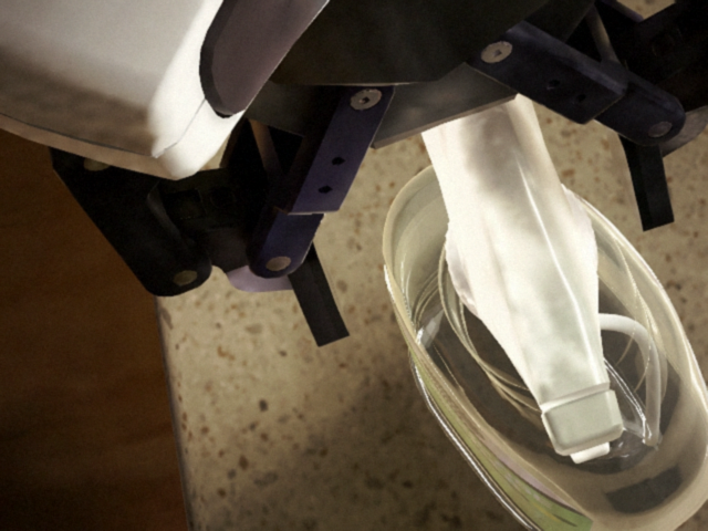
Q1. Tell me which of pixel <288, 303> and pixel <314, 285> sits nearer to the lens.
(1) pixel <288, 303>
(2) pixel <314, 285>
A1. 2

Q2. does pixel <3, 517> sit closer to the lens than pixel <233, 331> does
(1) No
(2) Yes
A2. 1

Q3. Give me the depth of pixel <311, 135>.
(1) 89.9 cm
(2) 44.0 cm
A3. 2

